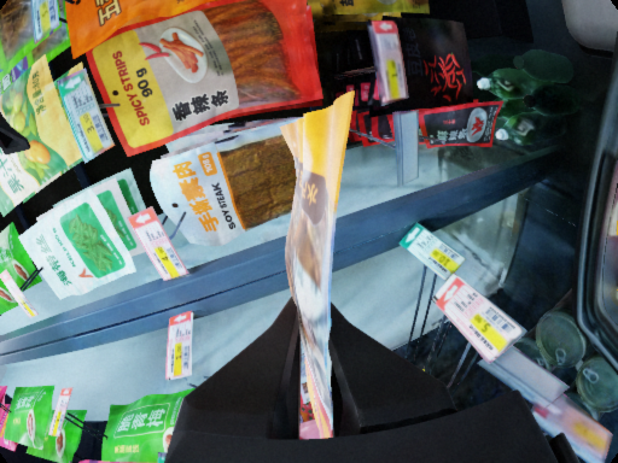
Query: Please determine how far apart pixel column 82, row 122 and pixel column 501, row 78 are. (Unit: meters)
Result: About 0.621 meters
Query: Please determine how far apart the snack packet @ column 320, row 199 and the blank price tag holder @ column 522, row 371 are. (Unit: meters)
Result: About 0.248 meters
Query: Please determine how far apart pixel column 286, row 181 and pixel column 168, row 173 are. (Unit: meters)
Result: About 0.165 meters
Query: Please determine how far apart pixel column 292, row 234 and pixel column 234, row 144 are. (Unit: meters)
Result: About 0.257 meters
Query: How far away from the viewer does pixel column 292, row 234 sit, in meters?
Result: About 0.098 meters
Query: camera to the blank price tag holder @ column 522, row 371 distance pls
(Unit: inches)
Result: About 6.2 inches
